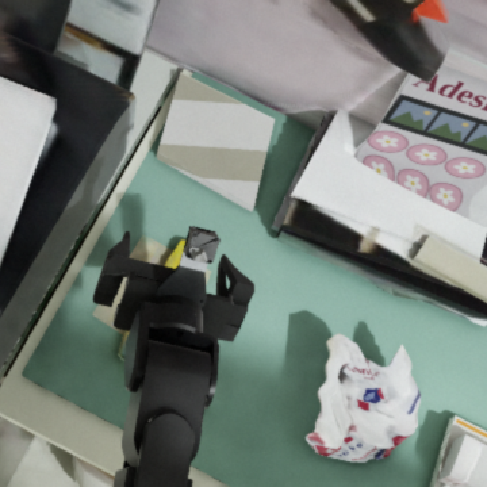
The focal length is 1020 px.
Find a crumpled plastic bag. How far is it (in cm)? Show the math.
Pixel: (348, 421)
Edge pixels: (318, 391), (417, 411)
Size in the image = sqrt((417 - 318)^2 + (411 - 391)^2) = 101 px
Real size: about 11.4 cm
Depth = focal length * real size / size in the image = 1020 * 11.4 / 101 = 115.1 cm
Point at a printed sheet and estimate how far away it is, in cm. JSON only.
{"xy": [452, 146], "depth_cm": 112.4}
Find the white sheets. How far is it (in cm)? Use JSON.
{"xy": [336, 150], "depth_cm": 119.9}
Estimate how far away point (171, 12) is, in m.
1.22
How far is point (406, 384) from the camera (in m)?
1.11
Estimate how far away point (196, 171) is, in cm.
123.2
